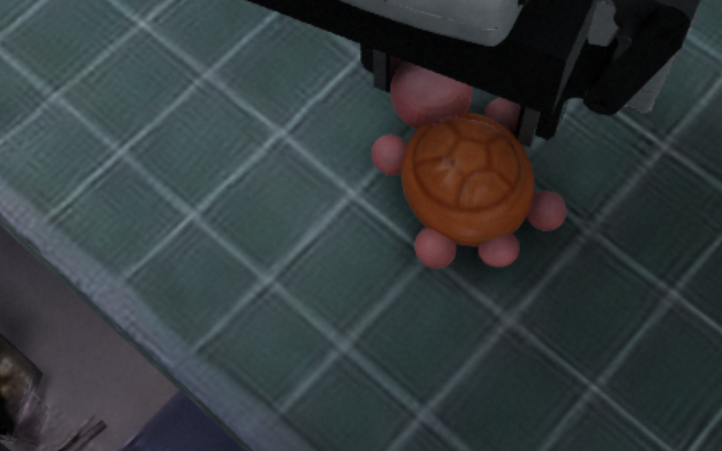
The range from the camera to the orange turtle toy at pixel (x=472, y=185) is 42 cm.
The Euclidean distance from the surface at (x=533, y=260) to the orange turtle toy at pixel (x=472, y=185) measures 5 cm.
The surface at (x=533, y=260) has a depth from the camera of 45 cm.
